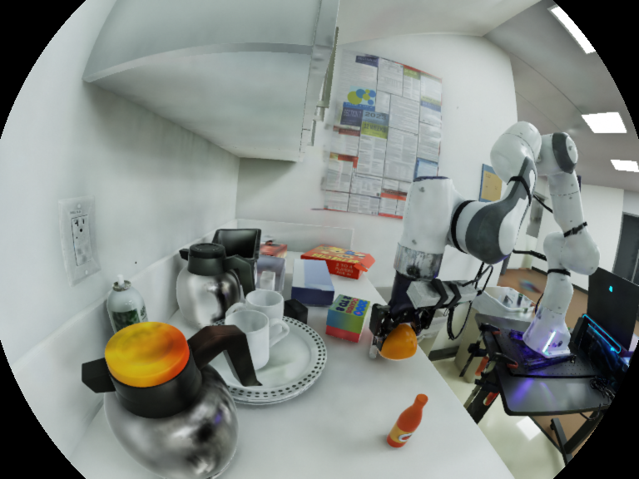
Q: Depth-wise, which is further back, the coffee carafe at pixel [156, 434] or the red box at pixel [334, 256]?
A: red box
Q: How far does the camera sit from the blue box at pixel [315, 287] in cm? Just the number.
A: 65.1
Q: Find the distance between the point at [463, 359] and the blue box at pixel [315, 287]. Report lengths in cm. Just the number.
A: 158.3
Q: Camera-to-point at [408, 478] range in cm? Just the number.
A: 16.9
